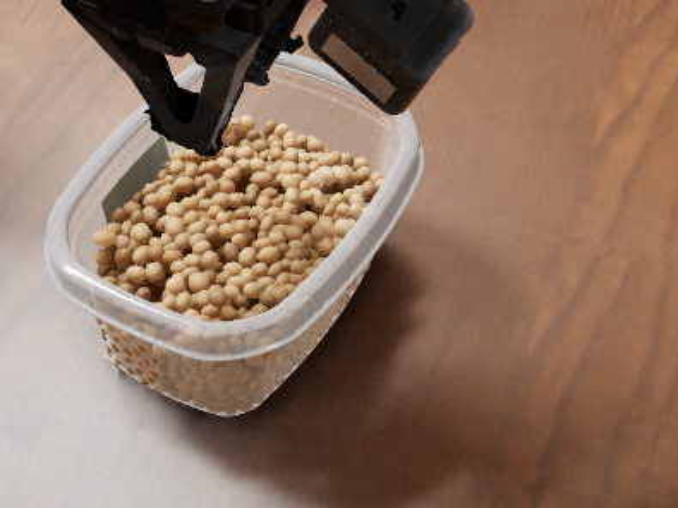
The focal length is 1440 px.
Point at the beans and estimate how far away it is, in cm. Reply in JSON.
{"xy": [157, 193], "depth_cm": 61.0}
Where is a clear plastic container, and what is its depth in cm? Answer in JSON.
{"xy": [385, 136], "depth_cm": 62.8}
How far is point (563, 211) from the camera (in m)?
0.69
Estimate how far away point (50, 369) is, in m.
0.62
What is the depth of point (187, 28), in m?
0.48
